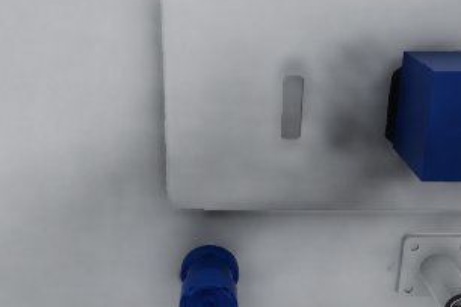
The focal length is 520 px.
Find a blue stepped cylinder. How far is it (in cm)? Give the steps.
Location: (206, 266)
Opposite edges: (179, 291), (236, 291)
Apparent size = 236 - 179 = 57 px
True size: about 1.3 cm
Depth = focal length * true size / apparent size = 520 * 1.3 / 57 = 11.9 cm
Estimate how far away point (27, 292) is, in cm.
13.4
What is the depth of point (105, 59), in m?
0.114
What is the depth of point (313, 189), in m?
0.115
